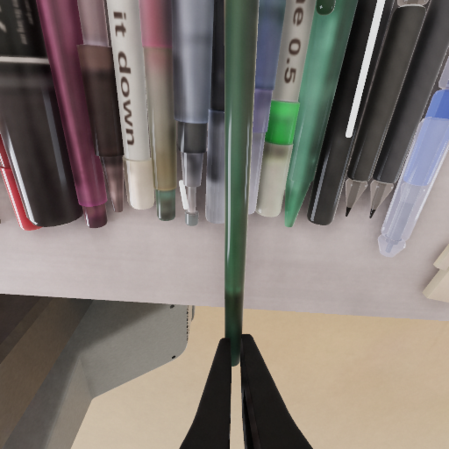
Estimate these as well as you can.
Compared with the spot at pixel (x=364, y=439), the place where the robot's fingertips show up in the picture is higher.
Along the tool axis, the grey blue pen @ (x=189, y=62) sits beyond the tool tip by 3.1 centimetres.
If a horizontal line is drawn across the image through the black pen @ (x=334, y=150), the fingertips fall below it.
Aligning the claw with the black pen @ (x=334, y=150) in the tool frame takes 3.3 centimetres to the right and 6.0 centimetres up.
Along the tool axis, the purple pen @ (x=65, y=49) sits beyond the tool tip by 3.4 centimetres.
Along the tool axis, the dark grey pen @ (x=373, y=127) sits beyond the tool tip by 3.1 centimetres.
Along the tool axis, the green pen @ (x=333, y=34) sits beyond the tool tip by 3.1 centimetres.
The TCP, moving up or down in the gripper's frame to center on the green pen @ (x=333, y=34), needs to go 9.1 centimetres up.
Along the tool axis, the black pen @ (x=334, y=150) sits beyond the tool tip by 3.1 centimetres.
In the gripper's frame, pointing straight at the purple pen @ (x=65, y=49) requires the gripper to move up.
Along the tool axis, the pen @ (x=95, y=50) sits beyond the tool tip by 3.4 centimetres.
